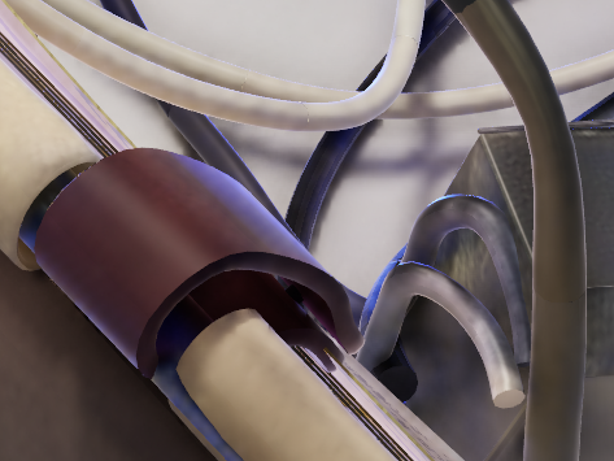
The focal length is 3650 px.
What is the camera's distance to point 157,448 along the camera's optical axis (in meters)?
0.337

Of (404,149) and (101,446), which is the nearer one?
(101,446)

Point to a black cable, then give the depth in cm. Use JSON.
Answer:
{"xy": [553, 269], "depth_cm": 43.1}

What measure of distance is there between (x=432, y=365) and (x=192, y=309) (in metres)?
0.147

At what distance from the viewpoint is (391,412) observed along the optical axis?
44.8cm

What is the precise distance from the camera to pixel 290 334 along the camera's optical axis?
0.340 meters

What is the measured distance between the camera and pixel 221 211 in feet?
1.083

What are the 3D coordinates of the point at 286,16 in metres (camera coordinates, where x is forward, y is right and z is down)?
(0.533, -0.003, -0.031)

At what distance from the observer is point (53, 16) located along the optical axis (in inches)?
17.78

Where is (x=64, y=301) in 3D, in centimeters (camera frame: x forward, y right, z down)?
(34.3, -2.3, 0.7)

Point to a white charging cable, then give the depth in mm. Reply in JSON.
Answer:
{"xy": [242, 94], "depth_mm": 465}

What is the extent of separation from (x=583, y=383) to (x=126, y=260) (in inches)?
5.21

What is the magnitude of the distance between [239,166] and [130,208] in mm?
182

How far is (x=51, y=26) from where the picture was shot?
45.1 centimetres

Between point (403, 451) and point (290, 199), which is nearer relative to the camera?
point (403, 451)

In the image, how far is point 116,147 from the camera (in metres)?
0.376

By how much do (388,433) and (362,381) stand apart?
8.4cm

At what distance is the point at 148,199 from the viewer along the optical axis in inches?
12.84
